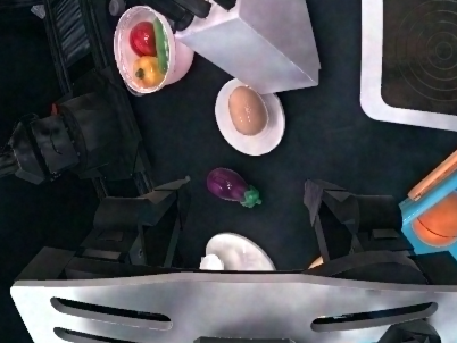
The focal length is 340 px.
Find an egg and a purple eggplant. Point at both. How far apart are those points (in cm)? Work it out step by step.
Egg: at (248, 105), depth ≈ 37.3 cm
Purple eggplant: at (239, 191), depth ≈ 43.2 cm
Gap in the image plane ≈ 10.9 cm
Depth gap = 43.2 - 37.3 = 5.9 cm
Distance = √(gap in the image plane² + depth gap²) = √(10.9² + 5.9²) = 12.4 cm
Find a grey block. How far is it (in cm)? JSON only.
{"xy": [257, 56], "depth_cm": 29.4}
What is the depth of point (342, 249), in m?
0.15
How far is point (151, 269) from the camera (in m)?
0.10
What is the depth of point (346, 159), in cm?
37.0
